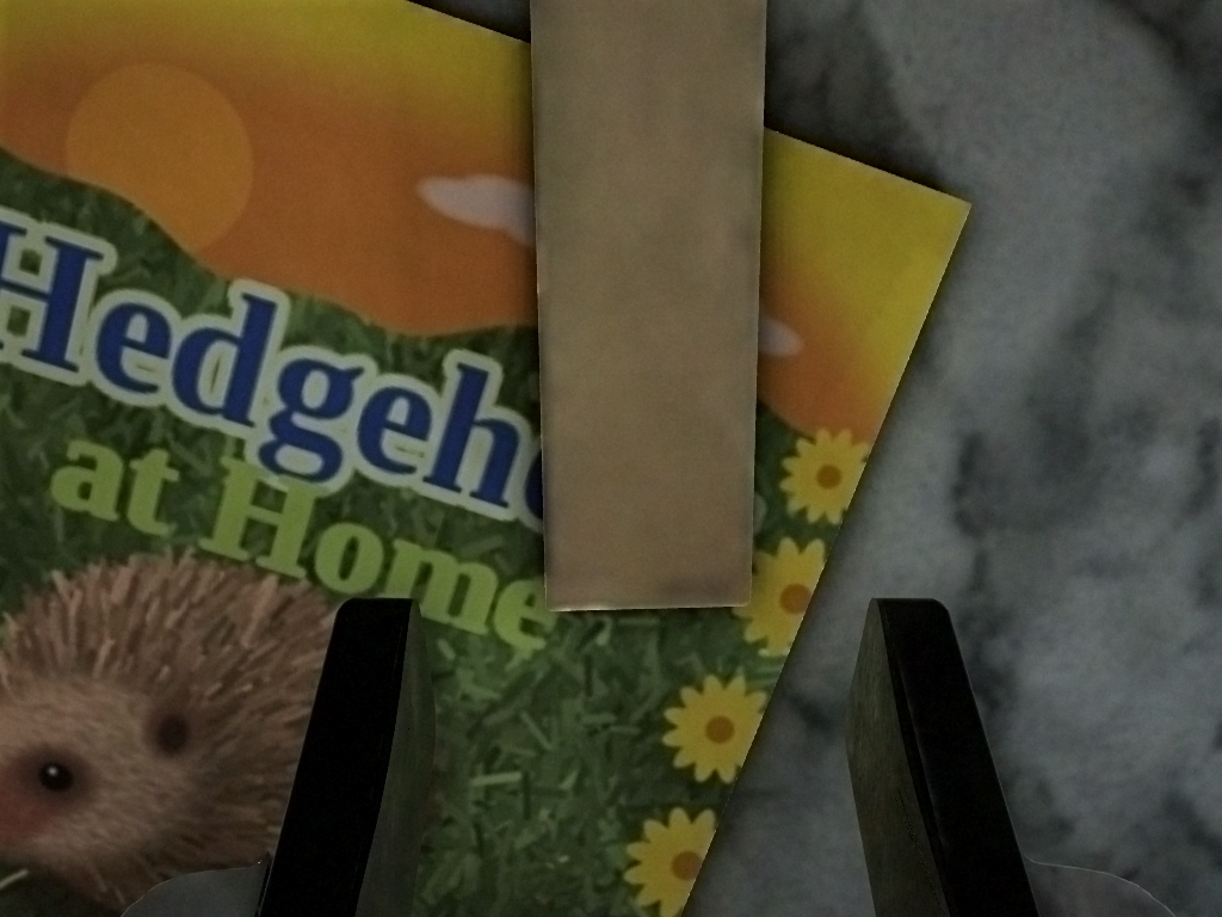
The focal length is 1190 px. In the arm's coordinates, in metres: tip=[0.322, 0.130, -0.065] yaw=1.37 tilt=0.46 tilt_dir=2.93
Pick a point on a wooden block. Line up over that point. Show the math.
Wooden block: pixel (689, 183)
Spot straight below the gripper: (631, 564)
Gap right in the image ≈ 0.006 m
Gap up in the image ≈ 0.044 m
Image right, in the arm's axes = (cos(yaw), sin(yaw)) = (cos(1.37), sin(1.37)) = (0.199, 0.980)
Image up, in the arm's axes = (-sin(yaw), cos(yaw)) = (-0.980, 0.199)
Move = gap right × image right + gap up × image up = 0.006 × (0.199, 0.980) + 0.044 × (-0.980, 0.199) = (-0.042, 0.015) m
Target = tip + move = (0.322, 0.130) + (-0.042, 0.015) = (0.280, 0.145) m
Length of the move = √((-0.042)² + 0.015²) = 0.045 m
Already lined up (within 0.02 m)? 0.045 ≥ 0.02, so no
